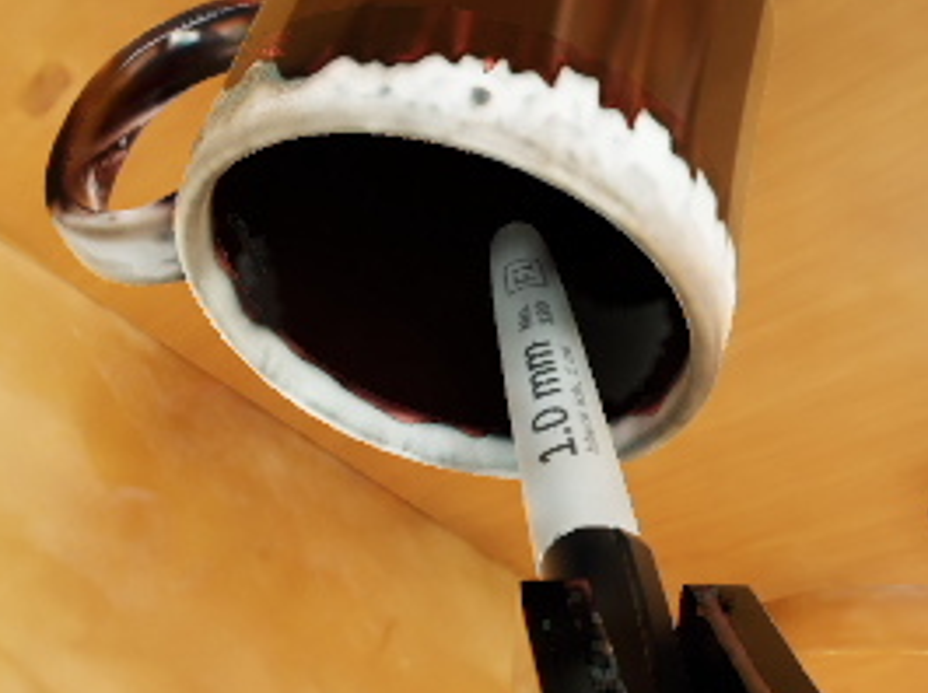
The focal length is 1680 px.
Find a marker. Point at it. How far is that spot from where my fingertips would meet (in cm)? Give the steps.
Where the fingertips would meet: at (623, 671), depth ~ 17.0 cm
Marker: at (520, 271), depth ~ 24.1 cm
Ahead = object depth - fingertip depth = 24.1 - 17.0 = 7.1 cm
Right of the fingertips ~ -0.2 cm
Down from the fingertips ~ -4.8 cm
Straight-line distance = sqrt(ahead**2 + right**2 + down**2) = sqrt(7.1**2 + (-0.2)**2 + (-4.8)**2) = 8.6 cm
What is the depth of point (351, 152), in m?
0.26
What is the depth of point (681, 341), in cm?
22.6
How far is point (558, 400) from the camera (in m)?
0.21
